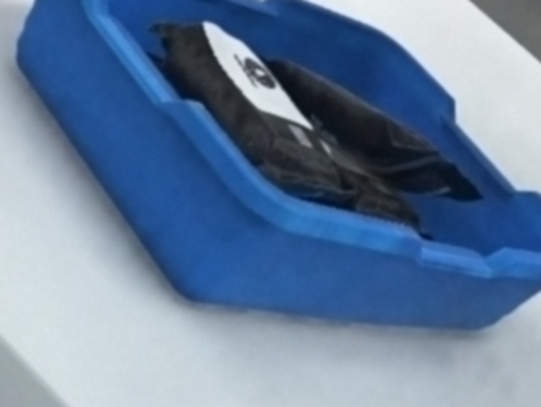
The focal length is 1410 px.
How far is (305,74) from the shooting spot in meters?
0.81

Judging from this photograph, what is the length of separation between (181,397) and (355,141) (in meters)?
0.24

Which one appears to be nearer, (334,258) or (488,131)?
(334,258)

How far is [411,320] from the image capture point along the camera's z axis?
0.77 metres

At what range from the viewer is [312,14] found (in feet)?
2.89

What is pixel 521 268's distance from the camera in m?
0.75

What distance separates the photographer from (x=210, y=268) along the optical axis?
25.02 inches

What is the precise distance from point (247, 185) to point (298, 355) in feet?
0.39

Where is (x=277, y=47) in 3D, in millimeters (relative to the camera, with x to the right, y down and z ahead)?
(4, -96, 877)

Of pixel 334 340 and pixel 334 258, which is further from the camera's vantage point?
pixel 334 340

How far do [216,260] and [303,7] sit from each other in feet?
0.94

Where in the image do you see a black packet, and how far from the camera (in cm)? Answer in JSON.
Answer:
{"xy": [208, 57], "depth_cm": 73.0}

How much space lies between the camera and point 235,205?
2.029ft

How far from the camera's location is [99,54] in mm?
685

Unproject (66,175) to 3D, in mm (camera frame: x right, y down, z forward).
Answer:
(-98, -14, 683)

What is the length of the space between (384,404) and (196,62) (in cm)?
19.8

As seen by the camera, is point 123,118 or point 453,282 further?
point 453,282

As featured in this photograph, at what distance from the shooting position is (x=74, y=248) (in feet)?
2.07
